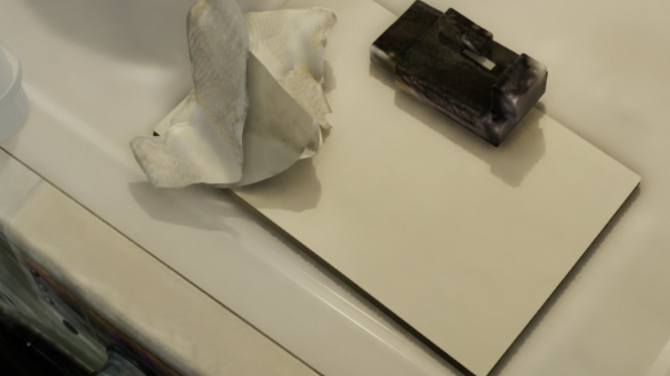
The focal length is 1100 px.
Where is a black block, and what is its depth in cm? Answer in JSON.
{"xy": [494, 102], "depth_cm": 73.7}
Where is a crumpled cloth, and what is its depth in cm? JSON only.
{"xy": [239, 100], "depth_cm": 69.8}
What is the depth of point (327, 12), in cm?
77.7
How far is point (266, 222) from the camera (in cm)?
74.3
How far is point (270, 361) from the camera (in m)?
0.700
